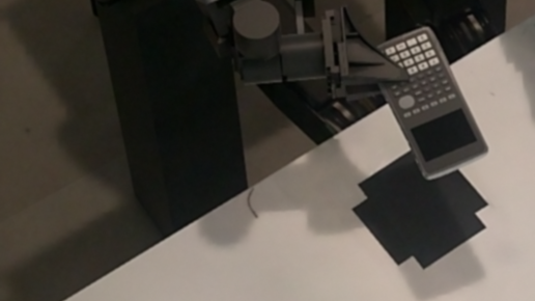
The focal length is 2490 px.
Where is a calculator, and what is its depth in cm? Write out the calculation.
Location: (428, 136)
Opposite edges: (396, 37), (458, 169)
Size in pixels = √((458 - 396)² + (169 - 37)²) = 146 px
Real size ≈ 19.0 cm
Distance = focal length · real size / size in pixels = 2490 · 19.0 / 146 = 324.0 cm
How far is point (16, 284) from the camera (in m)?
4.004
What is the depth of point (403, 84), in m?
3.082
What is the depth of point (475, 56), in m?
3.327
